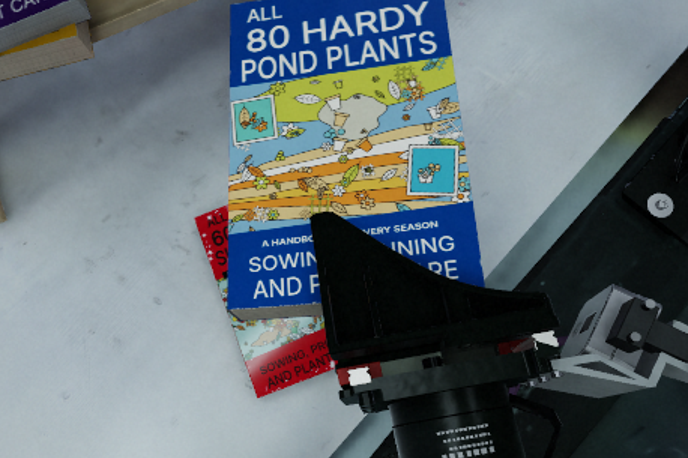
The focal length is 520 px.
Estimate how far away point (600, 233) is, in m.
0.536
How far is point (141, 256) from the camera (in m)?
0.565
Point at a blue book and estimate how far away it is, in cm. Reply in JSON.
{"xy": [374, 77], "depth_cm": 29.6}
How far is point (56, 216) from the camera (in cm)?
57.9
